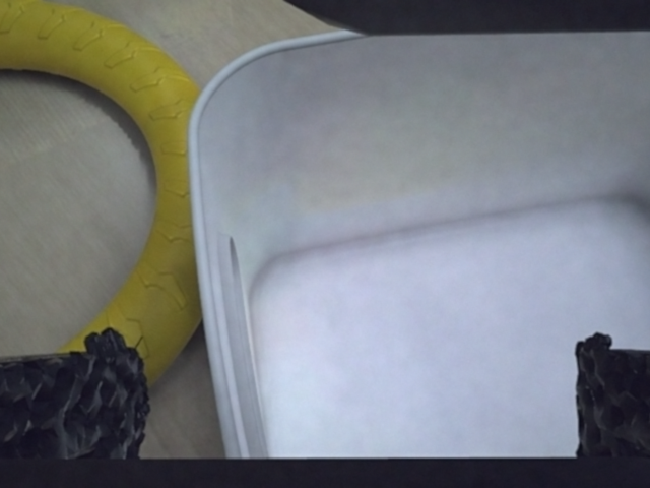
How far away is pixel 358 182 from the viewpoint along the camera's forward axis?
0.305 m

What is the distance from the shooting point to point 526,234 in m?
0.358

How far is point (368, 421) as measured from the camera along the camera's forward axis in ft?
1.010

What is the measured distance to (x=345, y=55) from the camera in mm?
238

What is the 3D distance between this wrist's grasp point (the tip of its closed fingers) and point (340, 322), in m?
0.221

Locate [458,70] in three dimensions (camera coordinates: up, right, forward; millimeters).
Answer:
(68, 53, 259)

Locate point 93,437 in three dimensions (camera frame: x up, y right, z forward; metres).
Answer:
(-0.026, -0.031, 0.086)

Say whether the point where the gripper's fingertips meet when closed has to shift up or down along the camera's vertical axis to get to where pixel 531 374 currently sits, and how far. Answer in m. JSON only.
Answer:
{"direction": "down", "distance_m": 0.040}

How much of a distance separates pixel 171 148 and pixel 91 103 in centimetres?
9.5

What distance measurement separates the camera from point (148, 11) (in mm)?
432

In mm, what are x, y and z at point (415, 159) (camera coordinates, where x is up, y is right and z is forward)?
(39, 42, 301)

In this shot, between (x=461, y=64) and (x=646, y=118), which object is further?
(x=646, y=118)

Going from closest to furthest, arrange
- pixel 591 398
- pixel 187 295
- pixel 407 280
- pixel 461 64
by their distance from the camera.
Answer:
pixel 591 398
pixel 461 64
pixel 187 295
pixel 407 280

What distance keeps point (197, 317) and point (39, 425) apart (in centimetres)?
23.9

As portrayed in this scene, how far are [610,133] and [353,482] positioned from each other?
1.069 feet

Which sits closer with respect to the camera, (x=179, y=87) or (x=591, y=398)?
(x=591, y=398)

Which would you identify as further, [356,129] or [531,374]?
[531,374]

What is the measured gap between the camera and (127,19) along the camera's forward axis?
0.428m

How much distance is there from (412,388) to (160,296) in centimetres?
12.7

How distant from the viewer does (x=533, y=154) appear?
1.043 ft

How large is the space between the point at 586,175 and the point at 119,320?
244 mm

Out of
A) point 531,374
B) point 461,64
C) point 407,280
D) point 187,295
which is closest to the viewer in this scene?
point 461,64

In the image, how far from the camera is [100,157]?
377 millimetres

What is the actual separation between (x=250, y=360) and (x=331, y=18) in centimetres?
22.3

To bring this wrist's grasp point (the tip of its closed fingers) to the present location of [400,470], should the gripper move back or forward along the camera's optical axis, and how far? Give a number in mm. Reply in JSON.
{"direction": "back", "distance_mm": 82}

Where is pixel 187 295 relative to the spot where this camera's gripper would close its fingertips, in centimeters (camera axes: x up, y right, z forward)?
(0.0, -6.9, 19.0)

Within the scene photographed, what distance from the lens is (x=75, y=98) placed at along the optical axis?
396mm
